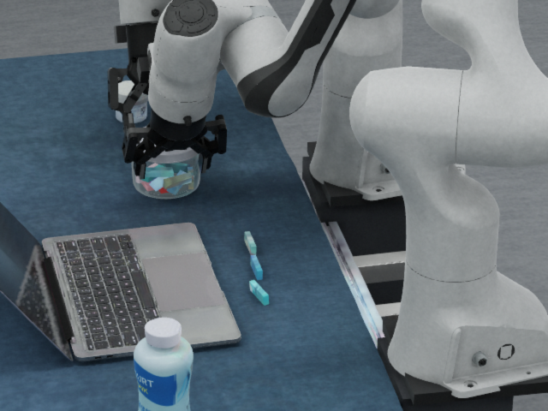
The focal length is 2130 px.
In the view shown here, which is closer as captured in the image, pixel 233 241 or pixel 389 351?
pixel 389 351

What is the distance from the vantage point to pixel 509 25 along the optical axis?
8.076 feet

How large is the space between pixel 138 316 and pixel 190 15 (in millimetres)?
391

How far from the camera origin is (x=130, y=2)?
301.4 cm

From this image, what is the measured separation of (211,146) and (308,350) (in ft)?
1.36

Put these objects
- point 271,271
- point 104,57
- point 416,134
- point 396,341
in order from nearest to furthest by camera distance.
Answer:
point 416,134, point 396,341, point 271,271, point 104,57

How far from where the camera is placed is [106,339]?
8.786 feet

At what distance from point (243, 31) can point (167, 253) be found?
0.32m

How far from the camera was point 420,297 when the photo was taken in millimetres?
2570

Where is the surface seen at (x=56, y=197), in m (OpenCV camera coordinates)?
(-0.309, -0.012, 3.022)

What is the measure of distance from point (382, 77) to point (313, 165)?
60.3 centimetres

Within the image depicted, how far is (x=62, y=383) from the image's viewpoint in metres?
2.61

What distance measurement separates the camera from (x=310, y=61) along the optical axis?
2.74 m

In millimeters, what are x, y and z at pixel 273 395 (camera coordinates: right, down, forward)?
(-1, 231, 2594)

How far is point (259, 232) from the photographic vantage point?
2941mm

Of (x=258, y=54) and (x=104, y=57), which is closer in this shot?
(x=258, y=54)

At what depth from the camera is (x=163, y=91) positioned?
2809 mm
